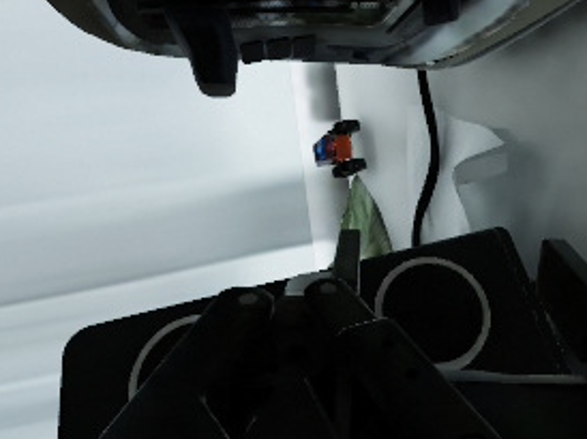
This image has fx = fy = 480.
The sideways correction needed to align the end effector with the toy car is six centimetres left.
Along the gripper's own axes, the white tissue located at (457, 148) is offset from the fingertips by three centimetres right, one centimetre up and twelve centimetres forward.
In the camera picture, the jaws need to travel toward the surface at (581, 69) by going up.
